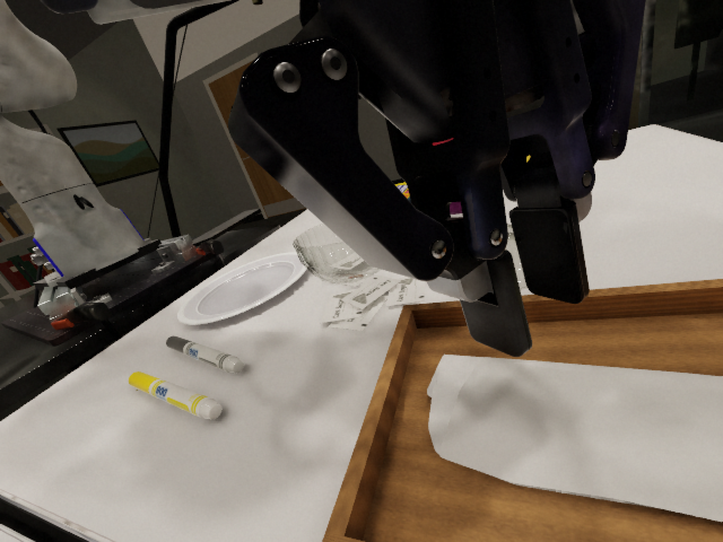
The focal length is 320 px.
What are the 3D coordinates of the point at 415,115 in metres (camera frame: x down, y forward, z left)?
(-0.039, 0.080, -0.014)

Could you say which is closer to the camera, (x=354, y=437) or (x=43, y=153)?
(x=354, y=437)

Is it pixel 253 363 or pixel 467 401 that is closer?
pixel 467 401

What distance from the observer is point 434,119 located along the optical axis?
0.256 ft

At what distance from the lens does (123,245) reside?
599 mm

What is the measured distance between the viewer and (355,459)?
0.14 m

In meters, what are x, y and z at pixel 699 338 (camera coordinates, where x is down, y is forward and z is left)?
(0.035, 0.164, -0.175)

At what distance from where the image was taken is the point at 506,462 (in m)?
0.14

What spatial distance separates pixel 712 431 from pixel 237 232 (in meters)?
0.87

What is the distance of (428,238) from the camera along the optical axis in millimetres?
74

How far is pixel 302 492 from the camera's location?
164 mm

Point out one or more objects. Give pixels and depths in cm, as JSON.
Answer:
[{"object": "white plate", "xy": [215, 302], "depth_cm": 44.5}, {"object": "sweetener packet", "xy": [337, 306], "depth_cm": 31.8}, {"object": "white paper napkin", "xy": [571, 420], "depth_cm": 13.6}, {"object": "yellow marker", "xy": [158, 391], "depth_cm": 26.5}, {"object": "gray marker", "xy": [236, 366], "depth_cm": 27.0}, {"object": "wooden tray wall", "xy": [359, 468], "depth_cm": 13.9}]

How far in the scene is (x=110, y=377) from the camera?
343 mm

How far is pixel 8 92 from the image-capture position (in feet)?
1.63

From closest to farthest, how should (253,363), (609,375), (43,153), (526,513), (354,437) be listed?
(526,513)
(609,375)
(354,437)
(253,363)
(43,153)

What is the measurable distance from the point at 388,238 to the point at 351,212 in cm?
1.0

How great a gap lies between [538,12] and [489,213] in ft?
0.16

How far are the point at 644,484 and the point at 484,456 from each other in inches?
2.13
